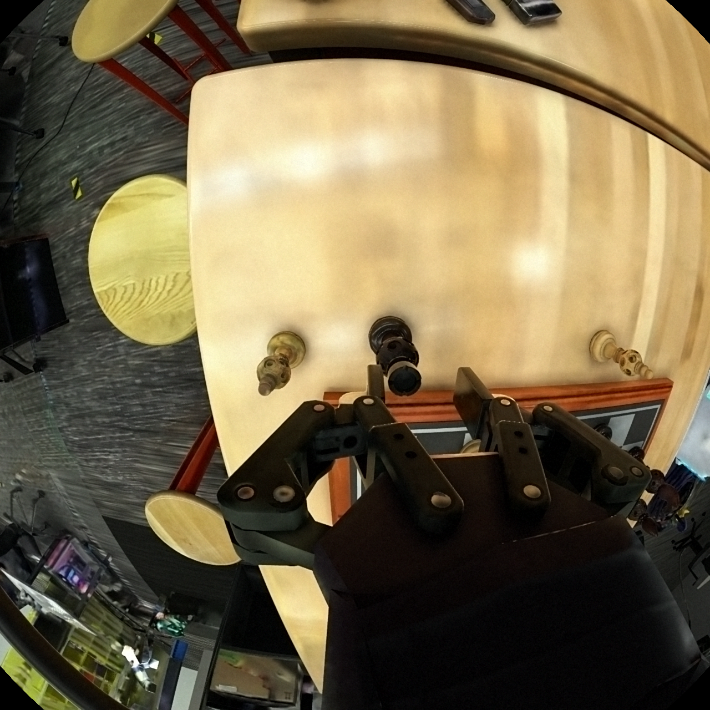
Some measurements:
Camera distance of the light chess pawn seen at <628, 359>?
19.0 centimeters

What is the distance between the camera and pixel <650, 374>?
17.0 centimeters

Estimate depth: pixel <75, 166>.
94.9 centimeters

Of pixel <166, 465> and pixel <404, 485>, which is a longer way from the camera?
Pixel <166, 465>

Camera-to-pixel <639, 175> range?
17.7 centimeters

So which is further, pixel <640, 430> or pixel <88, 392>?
Pixel <88, 392>

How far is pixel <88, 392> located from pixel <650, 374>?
208.4 centimeters

